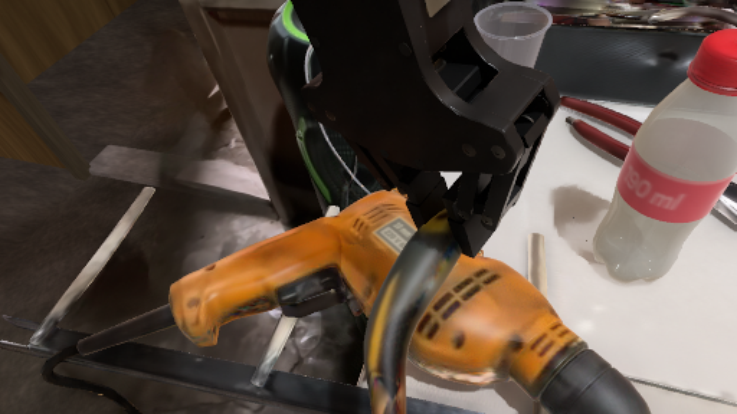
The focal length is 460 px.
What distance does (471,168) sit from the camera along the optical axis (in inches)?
5.17

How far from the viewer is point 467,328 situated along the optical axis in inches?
9.67

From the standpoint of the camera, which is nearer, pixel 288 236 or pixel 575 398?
pixel 575 398

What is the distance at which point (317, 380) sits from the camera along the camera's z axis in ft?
0.93

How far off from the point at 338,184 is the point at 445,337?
0.46 metres

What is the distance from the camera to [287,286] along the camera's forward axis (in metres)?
0.30

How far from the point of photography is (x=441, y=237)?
0.18 meters

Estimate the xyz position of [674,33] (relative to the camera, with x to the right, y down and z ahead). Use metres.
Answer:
(0.255, -0.145, 0.381)

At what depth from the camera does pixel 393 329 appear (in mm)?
164

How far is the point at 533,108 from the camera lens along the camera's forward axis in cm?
12.6

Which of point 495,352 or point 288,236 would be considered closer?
point 495,352

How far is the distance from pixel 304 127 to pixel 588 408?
492 millimetres

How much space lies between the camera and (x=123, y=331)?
0.961ft

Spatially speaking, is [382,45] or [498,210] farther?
[498,210]

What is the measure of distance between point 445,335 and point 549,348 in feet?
0.18

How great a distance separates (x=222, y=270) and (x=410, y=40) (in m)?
0.24

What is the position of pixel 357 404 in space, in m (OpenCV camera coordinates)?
(-0.006, 0.117, 0.270)
